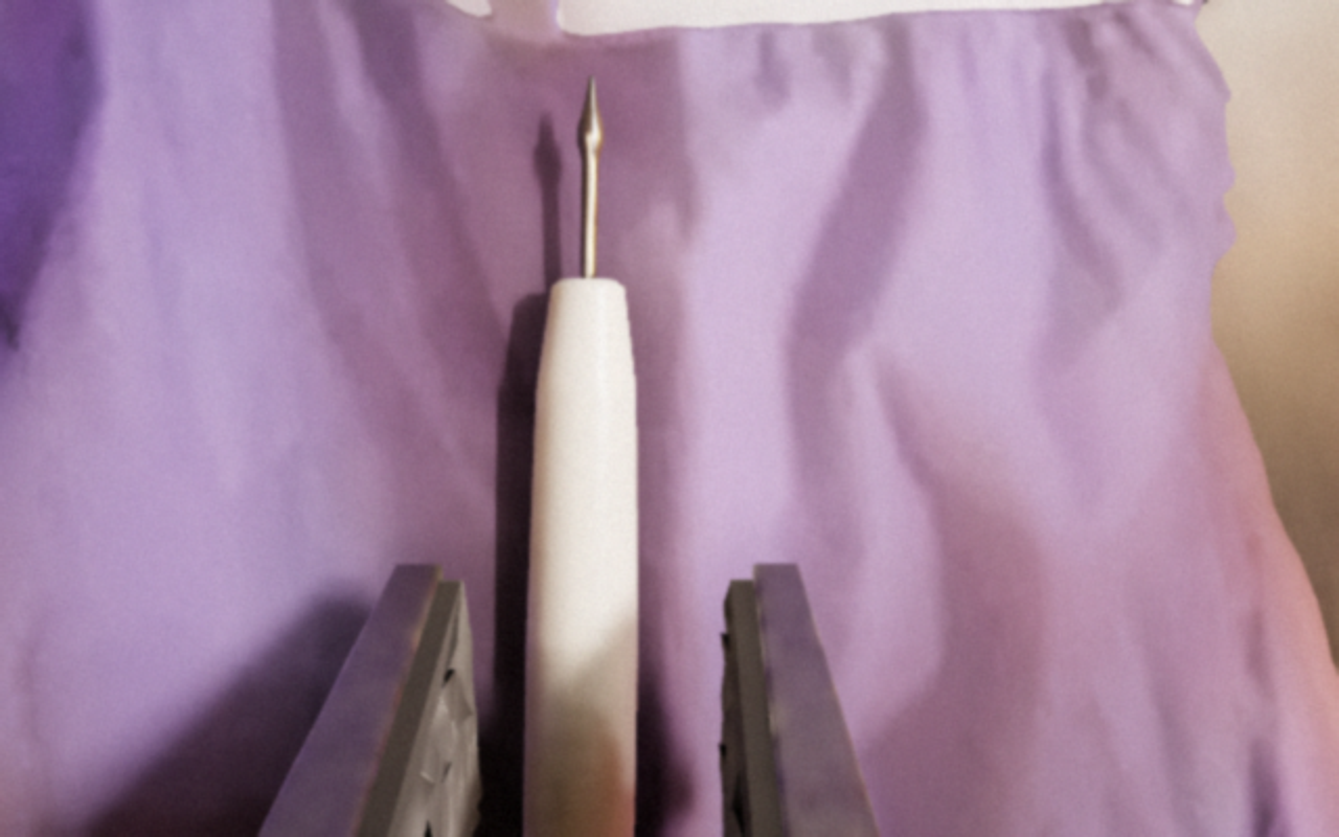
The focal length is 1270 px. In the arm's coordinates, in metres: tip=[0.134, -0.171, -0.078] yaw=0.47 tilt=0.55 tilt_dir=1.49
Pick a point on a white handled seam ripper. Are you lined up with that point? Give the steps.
White handled seam ripper: at (574, 547)
Where the gripper would land: (590, 683)
Error right in the picture ≈ -0.002 m
Error up in the picture ≈ 0.012 m
Picture right, in the arm's axes = (cos(yaw), sin(yaw)) = (cos(0.47), sin(0.47)) = (0.892, 0.453)
Picture up, in the arm's axes = (-sin(yaw), cos(yaw)) = (-0.453, 0.892)
Move = error right × picture right + error up × picture up = -0.002 × (0.892, 0.453) + 0.012 × (-0.453, 0.892) = (-0.007, 0.010) m
Goal = tip + move = (0.134, -0.171) + (-0.007, 0.010) = (0.127, -0.161) m
Length of the move = √((-0.007)² + 0.010²) = 0.012 m
Lined up (within 0.02 m)? 0.012 < 0.02, so yes
